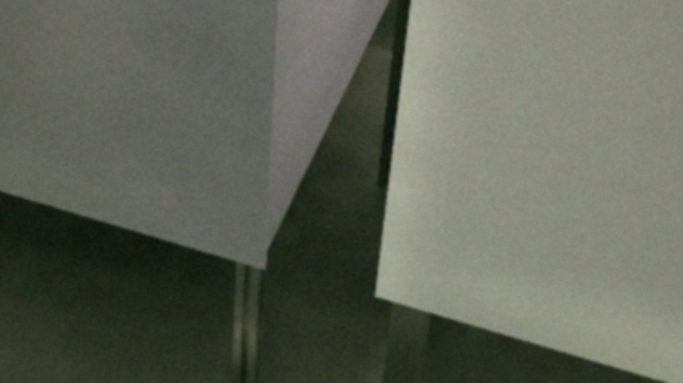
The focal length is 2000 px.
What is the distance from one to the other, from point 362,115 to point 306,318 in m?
0.461

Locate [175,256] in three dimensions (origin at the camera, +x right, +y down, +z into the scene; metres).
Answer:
(-0.268, 0.105, 3.220)

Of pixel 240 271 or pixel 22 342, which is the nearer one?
pixel 240 271

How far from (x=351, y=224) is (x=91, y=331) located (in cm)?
47.3

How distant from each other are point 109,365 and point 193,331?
0.144 meters

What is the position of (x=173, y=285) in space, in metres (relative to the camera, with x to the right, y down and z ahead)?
(-0.268, 0.150, 3.179)

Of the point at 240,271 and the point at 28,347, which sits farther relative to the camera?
the point at 28,347

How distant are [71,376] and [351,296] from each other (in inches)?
18.27

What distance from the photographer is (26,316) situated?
122.81 inches

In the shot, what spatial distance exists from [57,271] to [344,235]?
47.0 cm

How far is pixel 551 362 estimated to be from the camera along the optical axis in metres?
3.126

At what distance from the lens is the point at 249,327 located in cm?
243.2

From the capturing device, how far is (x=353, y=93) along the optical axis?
3.492 meters

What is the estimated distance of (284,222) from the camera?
3.283m

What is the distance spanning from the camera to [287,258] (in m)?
3.232

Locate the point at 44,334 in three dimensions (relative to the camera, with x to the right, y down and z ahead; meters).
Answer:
(-0.461, 0.223, 3.098)

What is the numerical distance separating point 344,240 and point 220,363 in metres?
0.323

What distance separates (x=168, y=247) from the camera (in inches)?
127.21

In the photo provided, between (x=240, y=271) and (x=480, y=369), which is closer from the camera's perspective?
(x=240, y=271)

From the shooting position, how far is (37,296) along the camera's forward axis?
123.90 inches

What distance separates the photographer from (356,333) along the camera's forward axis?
3.140 m
